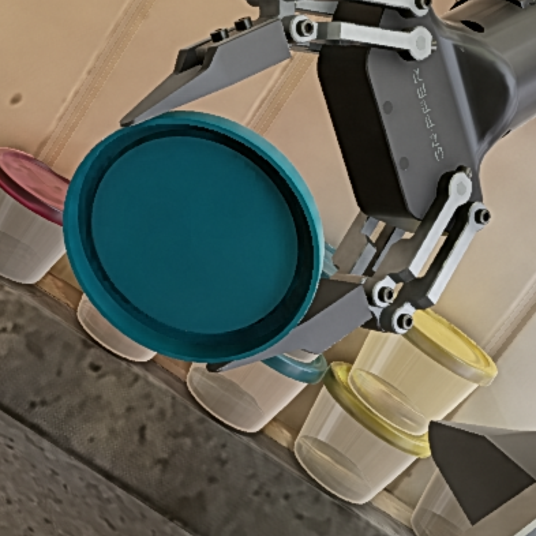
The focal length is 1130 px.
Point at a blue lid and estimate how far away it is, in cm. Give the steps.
Position in the image: (165, 197)
Edges: (99, 141), (290, 332)
Apparent span = sqrt((290 - 99)**2 + (332 - 141)**2) = 270 px
Physical span ~ 8.2 cm
Depth = focal length * physical span / apparent span = 1130 * 8.2 / 270 = 34.3 cm
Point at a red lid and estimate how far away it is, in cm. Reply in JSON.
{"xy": [38, 183], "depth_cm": 70.9}
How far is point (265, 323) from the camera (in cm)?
34.8
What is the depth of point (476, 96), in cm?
38.5
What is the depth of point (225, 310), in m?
0.349
